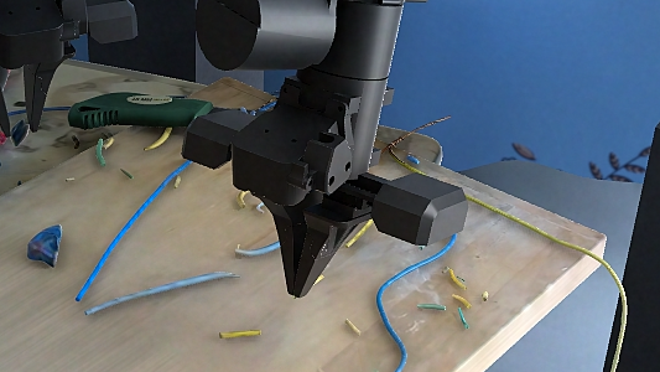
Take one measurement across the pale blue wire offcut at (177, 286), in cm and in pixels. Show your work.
True span: about 10.7 cm
Edge pixels: (91, 307), (231, 273)
Apparent span = sqrt((231 - 91)^2 + (307 - 273)^2) = 144 px
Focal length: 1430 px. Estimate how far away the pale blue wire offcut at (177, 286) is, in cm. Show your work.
Depth = focal length * true span / apparent span = 1430 * 10.7 / 144 = 106.3 cm
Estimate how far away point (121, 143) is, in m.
1.195
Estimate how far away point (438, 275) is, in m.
1.056
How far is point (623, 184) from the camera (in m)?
2.063
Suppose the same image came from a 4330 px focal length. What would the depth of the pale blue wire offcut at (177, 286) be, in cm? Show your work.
Depth = focal length * true span / apparent span = 4330 * 10.7 / 144 = 321.7 cm
